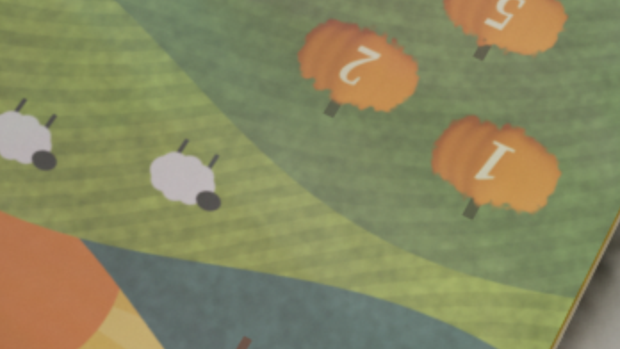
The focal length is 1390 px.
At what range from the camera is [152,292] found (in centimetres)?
22.8

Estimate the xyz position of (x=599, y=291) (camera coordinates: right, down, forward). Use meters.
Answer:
(0.048, 0.020, 0.230)

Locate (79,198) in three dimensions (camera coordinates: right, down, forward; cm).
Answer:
(-3.8, 0.4, 23.5)

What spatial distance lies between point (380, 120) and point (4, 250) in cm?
6.6

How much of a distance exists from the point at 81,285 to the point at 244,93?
4.3cm

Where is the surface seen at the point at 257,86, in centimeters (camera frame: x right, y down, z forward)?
(-0.9, -1.5, 24.3)

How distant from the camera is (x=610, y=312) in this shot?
22.8 cm

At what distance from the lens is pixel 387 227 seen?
231 mm

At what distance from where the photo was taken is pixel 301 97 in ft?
0.793

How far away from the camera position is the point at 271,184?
9.26 inches

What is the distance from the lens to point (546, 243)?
8.94 inches

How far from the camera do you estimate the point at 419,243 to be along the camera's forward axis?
229 mm

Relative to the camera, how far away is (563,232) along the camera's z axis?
22.7 cm

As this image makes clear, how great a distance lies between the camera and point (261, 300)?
0.227 metres

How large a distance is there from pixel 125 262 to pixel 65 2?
50 mm
